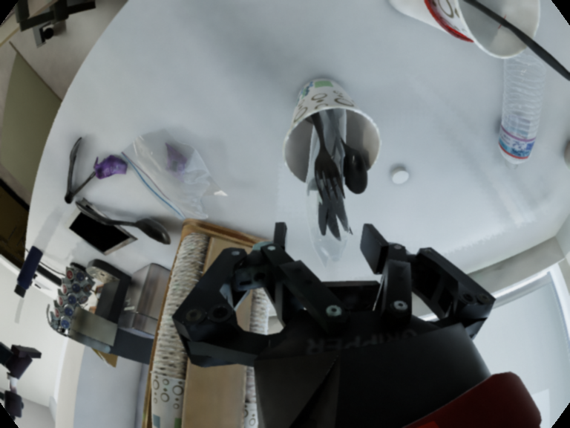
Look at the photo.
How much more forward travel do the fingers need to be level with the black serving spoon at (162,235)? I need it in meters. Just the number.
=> 0.278
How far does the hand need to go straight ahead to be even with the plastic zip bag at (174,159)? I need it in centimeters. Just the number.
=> 15.4
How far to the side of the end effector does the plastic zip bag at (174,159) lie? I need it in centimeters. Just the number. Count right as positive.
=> -18.6
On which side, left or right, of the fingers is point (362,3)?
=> right
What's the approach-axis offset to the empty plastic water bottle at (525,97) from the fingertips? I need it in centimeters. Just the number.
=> 4.2
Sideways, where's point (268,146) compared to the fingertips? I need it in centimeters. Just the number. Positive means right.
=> -5.3
